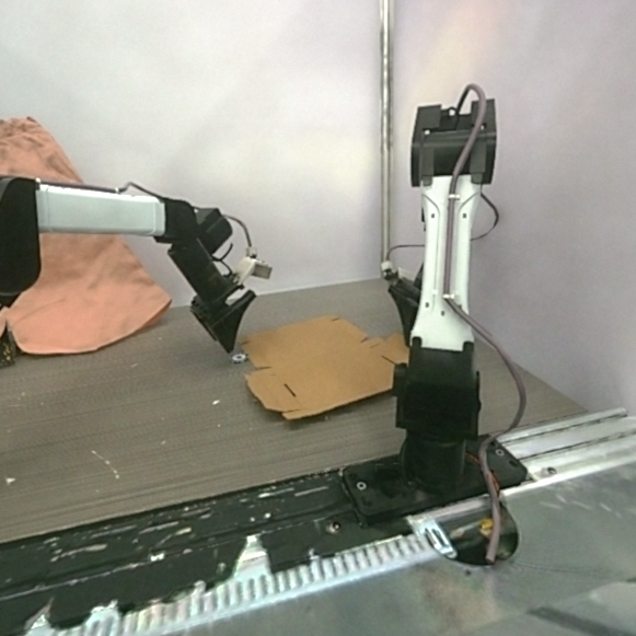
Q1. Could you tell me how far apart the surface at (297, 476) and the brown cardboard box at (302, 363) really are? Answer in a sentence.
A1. The surface at (297, 476) and the brown cardboard box at (302, 363) are 271 mm apart.

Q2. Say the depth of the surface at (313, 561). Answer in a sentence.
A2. The surface at (313, 561) has a depth from the camera of 385 mm.

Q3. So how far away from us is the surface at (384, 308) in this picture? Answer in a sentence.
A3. From the look of it, the surface at (384, 308) is 973 mm from the camera.

